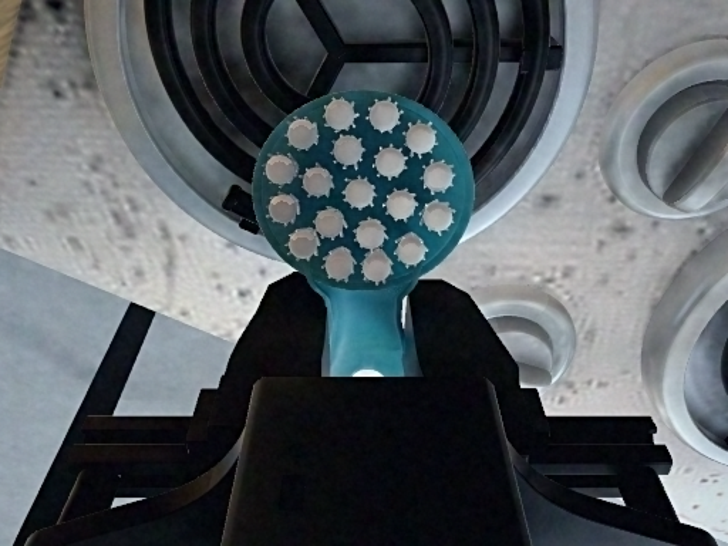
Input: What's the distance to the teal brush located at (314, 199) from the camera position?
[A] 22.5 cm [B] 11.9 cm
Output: B
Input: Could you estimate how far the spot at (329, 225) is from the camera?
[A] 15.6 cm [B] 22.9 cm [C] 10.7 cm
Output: C
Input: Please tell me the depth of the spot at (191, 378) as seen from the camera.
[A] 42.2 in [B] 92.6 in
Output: A
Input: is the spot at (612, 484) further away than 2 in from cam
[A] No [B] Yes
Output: B
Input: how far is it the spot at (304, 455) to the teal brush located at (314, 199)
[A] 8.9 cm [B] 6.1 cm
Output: B
